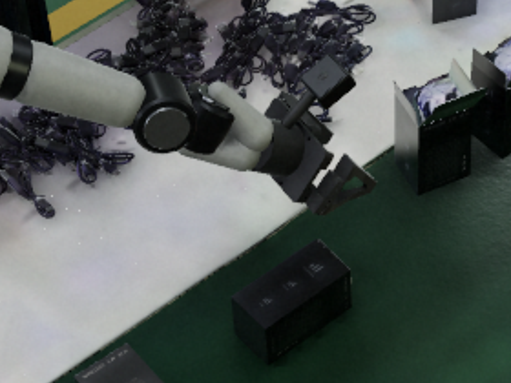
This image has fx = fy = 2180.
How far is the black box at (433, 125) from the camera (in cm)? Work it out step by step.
True size ~ 8.8 cm
Edges: (394, 127), (472, 125)
Size in pixels = sqrt((472 - 394)**2 + (127 - 125)**2) = 78 px
Depth = focal length * true size / size in pixels = 2180 * 8.8 / 78 = 245.9 cm
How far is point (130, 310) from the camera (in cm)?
234.0
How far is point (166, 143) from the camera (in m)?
2.122
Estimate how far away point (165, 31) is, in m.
2.587
